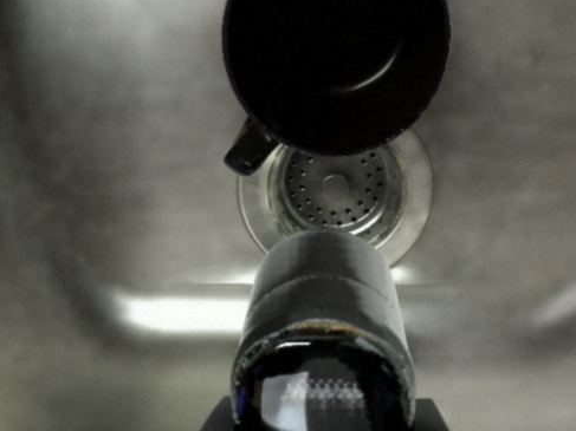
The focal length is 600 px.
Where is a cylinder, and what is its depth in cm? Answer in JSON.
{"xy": [289, 378], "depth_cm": 6.9}
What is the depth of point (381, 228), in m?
0.380
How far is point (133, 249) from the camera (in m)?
0.371
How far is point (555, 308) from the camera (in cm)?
38.5
